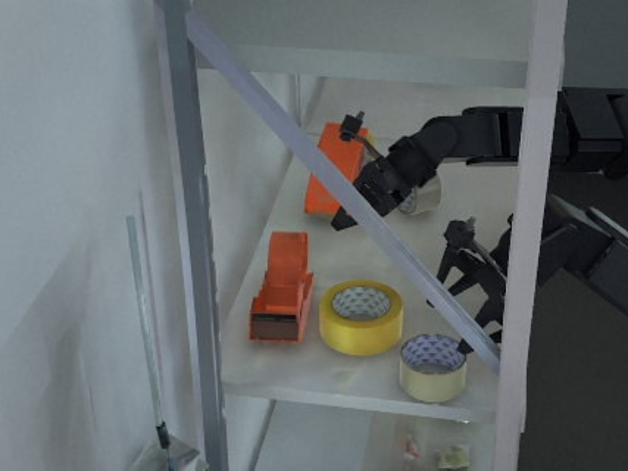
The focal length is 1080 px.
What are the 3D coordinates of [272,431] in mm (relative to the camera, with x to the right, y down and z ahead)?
(-72, 345, 1901)

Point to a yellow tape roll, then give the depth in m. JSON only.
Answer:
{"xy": [366, 302], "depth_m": 1.490}

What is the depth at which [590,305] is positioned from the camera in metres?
3.117

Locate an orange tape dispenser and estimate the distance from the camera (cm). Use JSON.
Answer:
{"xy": [288, 300], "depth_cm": 152.2}

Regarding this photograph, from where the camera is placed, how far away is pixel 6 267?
865 millimetres

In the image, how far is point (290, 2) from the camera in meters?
1.237

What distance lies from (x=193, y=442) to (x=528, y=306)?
54.2 cm

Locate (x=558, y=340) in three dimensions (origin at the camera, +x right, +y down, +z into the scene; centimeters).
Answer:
(67.5, 29.1, 298.0)

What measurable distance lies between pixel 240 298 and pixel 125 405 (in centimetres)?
38.3

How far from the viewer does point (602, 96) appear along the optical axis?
5.071 ft

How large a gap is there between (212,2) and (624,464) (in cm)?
177.9

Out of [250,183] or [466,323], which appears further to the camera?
[250,183]

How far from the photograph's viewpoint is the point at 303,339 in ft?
4.775

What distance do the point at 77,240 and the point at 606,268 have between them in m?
0.644

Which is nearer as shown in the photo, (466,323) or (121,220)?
(121,220)

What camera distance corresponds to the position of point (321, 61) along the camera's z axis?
3.690 ft

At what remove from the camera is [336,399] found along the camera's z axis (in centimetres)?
136.3

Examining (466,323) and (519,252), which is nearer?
(519,252)

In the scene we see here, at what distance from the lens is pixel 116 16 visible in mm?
1057
